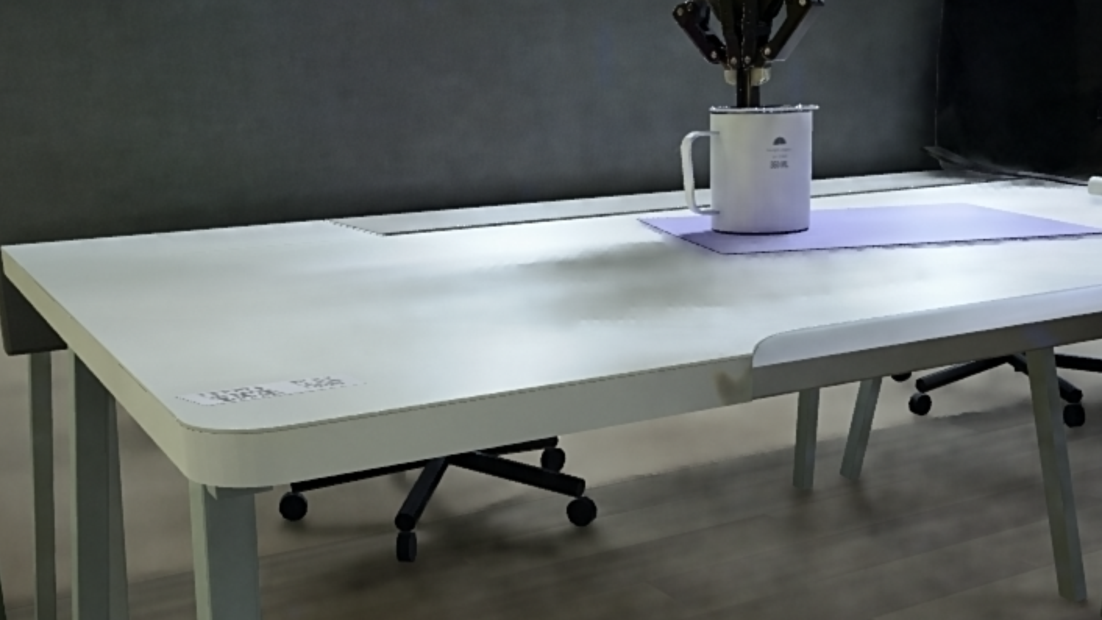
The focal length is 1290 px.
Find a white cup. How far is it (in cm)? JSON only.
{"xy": [767, 153], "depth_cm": 104.8}
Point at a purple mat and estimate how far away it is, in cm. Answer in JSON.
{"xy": [899, 222], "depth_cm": 112.6}
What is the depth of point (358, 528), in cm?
255.1
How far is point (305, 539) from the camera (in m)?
2.50
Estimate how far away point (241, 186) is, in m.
1.28
